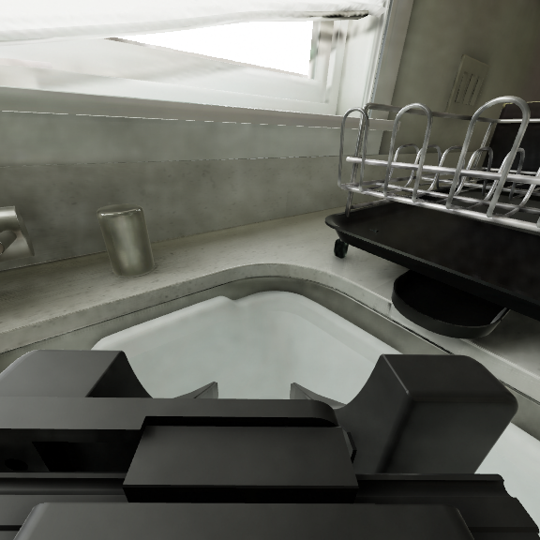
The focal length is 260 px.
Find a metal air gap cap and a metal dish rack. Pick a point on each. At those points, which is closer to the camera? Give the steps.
Metal air gap cap: pixel (134, 239), depth ≈ 26.3 cm
Metal dish rack: pixel (451, 209), depth ≈ 19.9 cm
Compare the depths: 19.9 < 26.3
Closer: metal dish rack
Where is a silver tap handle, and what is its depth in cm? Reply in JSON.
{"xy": [5, 224], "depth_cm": 20.6}
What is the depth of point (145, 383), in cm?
25.8
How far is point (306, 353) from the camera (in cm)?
31.8
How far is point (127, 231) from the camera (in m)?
0.255
